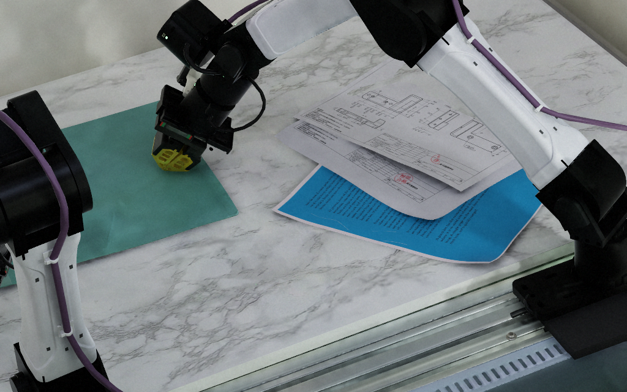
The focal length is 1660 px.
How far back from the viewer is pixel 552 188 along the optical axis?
1.79m

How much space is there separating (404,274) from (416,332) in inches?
4.08

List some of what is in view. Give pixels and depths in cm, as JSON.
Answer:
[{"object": "white printed paper sheet", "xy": [413, 124], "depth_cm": 216.9}, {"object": "blue paper sheet", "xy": [452, 238], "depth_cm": 195.9}]

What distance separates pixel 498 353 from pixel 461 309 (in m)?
0.11

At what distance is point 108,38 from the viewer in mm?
2362

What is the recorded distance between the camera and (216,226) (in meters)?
2.03

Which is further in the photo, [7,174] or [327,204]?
[327,204]

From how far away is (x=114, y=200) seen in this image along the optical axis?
2.09 m

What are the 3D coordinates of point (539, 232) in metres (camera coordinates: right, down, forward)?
(0.267, 0.043, 1.955)

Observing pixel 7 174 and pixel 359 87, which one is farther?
pixel 359 87

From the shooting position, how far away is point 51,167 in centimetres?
142.5

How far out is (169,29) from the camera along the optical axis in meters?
2.01

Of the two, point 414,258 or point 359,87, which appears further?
point 359,87

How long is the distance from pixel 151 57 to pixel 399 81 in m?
0.37

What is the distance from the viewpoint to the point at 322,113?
220.8cm

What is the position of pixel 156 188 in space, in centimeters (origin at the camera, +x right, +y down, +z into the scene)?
(-19.9, -1.0, 210.4)

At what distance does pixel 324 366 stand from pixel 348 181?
1.120 feet

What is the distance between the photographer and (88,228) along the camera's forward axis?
2.05 metres
